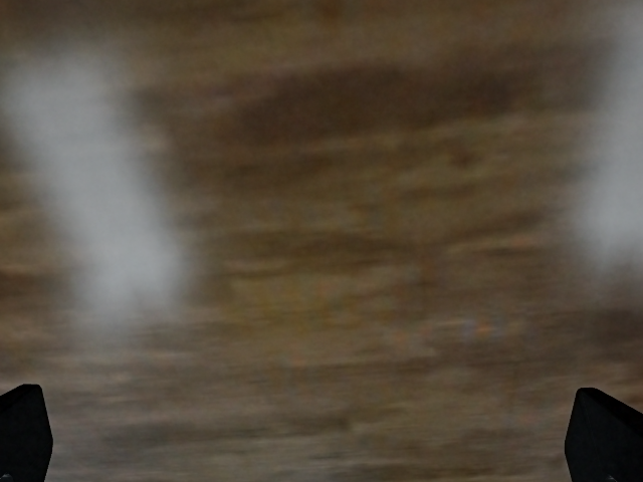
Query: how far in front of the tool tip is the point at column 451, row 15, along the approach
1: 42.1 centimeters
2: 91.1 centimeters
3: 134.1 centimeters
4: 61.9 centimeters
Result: 1
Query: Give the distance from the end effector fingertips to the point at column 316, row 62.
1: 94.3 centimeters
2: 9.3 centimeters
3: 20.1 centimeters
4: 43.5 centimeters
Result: 4
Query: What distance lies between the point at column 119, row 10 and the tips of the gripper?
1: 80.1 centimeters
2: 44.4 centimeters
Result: 2
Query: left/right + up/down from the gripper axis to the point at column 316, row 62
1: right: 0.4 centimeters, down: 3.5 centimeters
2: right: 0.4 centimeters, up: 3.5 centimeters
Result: 1
